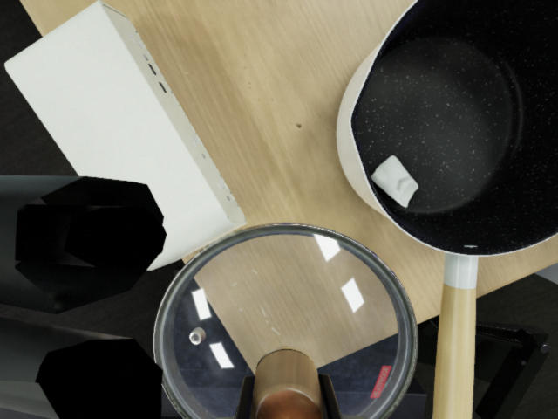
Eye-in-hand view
measured depth of the sachet at <400, 189> - 23.6 centimeters.
nearer to lens (the point at <136, 312> / the point at <129, 116>) - The point at <129, 116>.
the point at <514, 36> observed depth - 20.3 centimeters.
